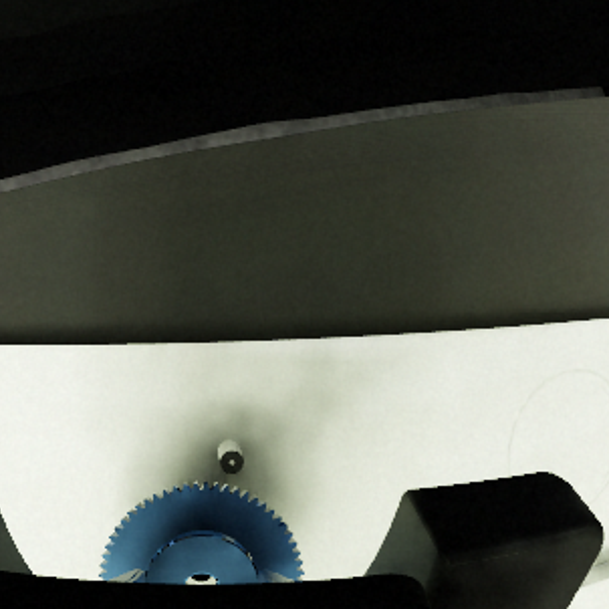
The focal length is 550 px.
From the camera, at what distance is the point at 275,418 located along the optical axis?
0.192 metres

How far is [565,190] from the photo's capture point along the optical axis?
0.747 feet

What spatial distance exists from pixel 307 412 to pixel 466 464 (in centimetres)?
6.8

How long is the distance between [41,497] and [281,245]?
128 millimetres

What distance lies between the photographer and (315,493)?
0.193 metres

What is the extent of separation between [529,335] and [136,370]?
0.151 meters

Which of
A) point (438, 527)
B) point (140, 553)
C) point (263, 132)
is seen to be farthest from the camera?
point (263, 132)

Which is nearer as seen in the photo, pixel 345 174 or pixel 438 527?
pixel 438 527

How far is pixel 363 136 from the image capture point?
211mm

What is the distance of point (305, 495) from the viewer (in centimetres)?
19.2

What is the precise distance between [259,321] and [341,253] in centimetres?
4.0

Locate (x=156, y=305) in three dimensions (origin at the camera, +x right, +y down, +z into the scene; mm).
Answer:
(-53, 1, 193)

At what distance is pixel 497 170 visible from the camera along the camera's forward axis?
0.221 meters

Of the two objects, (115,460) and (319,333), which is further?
(319,333)

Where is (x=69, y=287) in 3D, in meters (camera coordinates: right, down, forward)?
(-0.085, -0.006, 0.188)

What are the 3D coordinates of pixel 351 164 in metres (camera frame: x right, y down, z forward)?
(0.019, -0.054, 0.210)

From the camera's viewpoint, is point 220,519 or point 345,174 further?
point 345,174

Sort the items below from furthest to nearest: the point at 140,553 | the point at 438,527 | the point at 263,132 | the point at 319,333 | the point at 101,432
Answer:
1. the point at 263,132
2. the point at 319,333
3. the point at 101,432
4. the point at 140,553
5. the point at 438,527

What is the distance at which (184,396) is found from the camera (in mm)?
187

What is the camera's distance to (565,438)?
0.214 m

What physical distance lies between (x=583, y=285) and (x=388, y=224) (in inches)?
3.80

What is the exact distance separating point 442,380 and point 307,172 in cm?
9.3

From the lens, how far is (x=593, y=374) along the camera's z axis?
0.218 m
